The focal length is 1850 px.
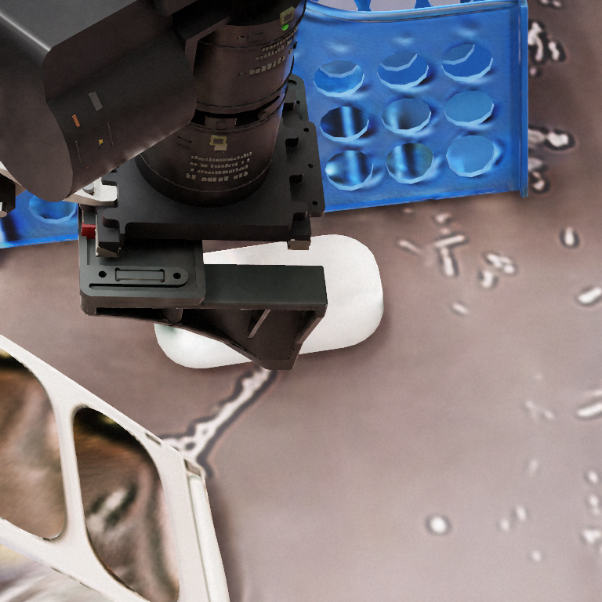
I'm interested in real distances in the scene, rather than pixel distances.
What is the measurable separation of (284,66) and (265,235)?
8.1 cm

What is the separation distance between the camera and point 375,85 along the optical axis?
84.2cm

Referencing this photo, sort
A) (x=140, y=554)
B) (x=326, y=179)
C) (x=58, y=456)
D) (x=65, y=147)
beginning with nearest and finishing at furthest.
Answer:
(x=65, y=147) < (x=58, y=456) < (x=140, y=554) < (x=326, y=179)

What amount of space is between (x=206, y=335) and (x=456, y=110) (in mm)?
221

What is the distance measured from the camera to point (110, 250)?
740 mm

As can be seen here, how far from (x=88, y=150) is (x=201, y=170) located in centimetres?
9.6

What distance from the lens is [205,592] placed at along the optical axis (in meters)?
0.73

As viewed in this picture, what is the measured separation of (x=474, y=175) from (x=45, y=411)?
0.903 feet

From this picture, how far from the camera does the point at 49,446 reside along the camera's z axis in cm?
70.0

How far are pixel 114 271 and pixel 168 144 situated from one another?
0.06m

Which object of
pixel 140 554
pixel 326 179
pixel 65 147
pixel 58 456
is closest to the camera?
pixel 65 147

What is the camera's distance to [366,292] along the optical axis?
83.7 cm

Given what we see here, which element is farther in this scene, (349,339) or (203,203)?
(349,339)

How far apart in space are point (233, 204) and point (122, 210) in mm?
45

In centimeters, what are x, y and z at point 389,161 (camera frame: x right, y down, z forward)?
(4.4, -6.9, 91.6)

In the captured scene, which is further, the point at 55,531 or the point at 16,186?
the point at 16,186

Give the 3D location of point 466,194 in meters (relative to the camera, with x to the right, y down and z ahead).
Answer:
(0.081, -0.052, 0.899)

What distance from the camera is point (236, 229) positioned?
74.6 centimetres

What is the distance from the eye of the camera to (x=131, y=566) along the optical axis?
2.423 ft

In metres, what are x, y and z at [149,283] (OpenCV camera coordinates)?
(-0.061, -0.007, 0.741)

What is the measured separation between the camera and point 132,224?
2.419 feet

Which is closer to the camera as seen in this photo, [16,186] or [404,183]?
[16,186]

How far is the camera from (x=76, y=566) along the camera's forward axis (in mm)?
661
